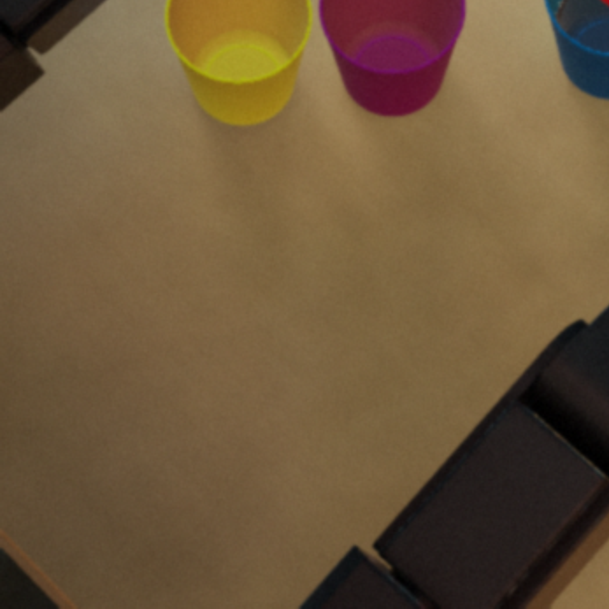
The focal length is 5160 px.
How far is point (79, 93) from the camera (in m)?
2.76
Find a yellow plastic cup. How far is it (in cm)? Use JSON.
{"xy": [241, 37], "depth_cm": 277.9}
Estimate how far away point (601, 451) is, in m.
2.48
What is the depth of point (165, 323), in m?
2.71
